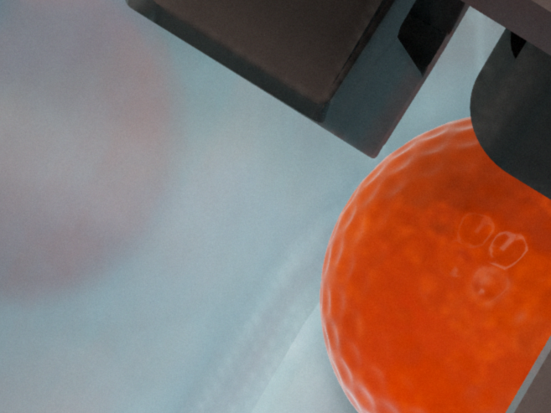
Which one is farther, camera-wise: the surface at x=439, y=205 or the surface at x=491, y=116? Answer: The surface at x=439, y=205 is more distant.
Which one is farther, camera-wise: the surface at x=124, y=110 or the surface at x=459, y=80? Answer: The surface at x=459, y=80 is more distant.
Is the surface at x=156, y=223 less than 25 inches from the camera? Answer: Yes
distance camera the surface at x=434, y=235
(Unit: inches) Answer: Estimated at 11.3 inches.
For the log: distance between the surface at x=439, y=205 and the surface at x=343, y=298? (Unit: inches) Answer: It's about 0.6 inches.
